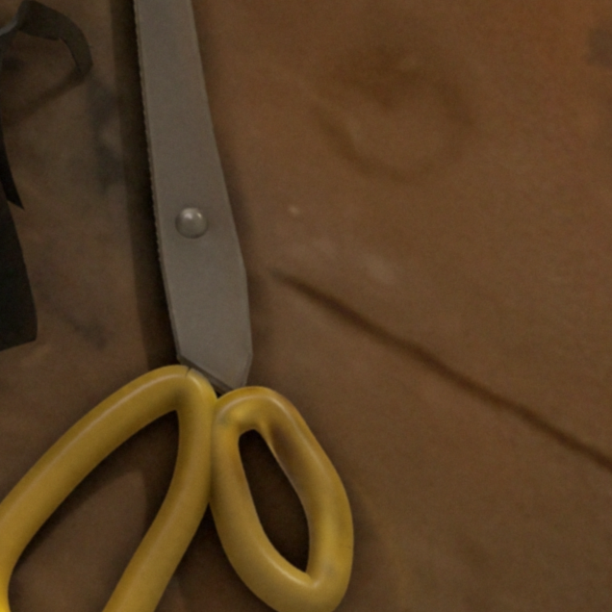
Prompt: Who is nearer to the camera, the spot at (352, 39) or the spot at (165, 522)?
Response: The spot at (165, 522) is closest.

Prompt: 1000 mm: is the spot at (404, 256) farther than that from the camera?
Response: no

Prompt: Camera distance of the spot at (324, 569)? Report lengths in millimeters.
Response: Estimated at 368 mm.

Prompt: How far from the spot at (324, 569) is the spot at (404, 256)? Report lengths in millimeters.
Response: 92 mm

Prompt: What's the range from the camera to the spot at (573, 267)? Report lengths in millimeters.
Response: 419 mm, roughly.

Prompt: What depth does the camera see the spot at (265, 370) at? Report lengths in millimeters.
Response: It's roughly 400 mm from the lens.

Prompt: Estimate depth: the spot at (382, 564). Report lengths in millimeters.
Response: Estimated at 384 mm.

